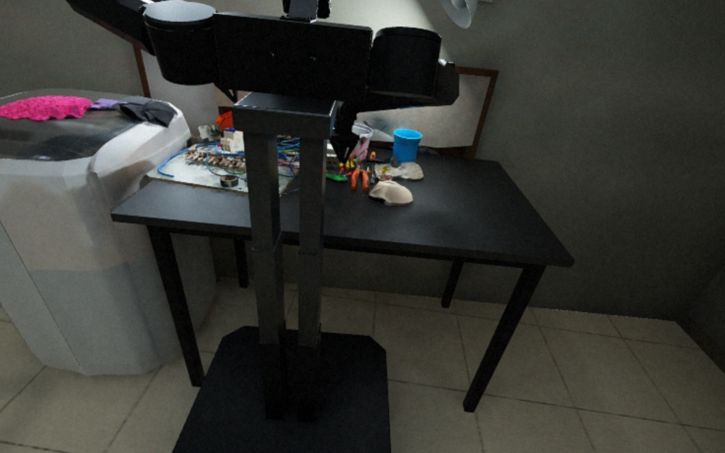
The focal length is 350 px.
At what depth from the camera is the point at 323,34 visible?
566 mm

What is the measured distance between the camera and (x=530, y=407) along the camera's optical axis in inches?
56.42

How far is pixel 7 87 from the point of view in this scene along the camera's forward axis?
1.377 metres

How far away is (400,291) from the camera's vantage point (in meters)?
1.902

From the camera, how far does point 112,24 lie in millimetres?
671

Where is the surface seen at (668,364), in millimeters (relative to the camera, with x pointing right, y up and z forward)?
(1482, -670, 1691)

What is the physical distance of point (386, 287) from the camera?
189.0 cm

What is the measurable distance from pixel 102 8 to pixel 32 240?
712 mm

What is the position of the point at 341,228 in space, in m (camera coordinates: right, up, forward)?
(-0.057, -0.006, 0.921)

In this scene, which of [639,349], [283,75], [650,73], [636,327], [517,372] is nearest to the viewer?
[283,75]

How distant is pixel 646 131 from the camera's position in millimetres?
1391

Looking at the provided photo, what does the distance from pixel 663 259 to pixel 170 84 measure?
2393 mm

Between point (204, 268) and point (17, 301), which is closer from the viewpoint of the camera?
point (17, 301)

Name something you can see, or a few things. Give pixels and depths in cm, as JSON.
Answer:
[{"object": "blue container", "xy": [408, 147], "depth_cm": 123.5}, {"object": "pink cloth", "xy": [20, 107], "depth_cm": 97.4}, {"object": "plastic bag", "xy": [408, 173], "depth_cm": 121.9}, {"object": "metal connector strips", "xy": [221, 160], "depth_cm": 114.4}, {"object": "white cloth", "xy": [390, 189], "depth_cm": 107.6}, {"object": "dark cloth", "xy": [146, 111], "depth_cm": 110.8}]

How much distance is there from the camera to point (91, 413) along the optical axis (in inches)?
48.82

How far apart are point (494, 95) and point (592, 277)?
1131 millimetres

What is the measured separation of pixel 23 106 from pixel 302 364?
42.51 inches

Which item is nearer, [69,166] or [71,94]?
[69,166]
